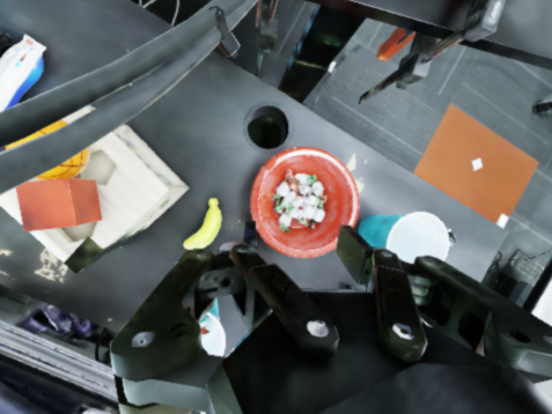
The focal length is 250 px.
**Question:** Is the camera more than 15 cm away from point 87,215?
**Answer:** Yes

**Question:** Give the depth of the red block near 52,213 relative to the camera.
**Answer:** About 22.6 cm

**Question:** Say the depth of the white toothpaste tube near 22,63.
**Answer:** About 34.4 cm

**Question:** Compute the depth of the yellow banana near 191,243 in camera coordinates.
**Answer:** About 40.7 cm

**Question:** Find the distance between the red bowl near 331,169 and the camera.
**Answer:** About 42.5 cm

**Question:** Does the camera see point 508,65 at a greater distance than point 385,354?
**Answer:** Yes

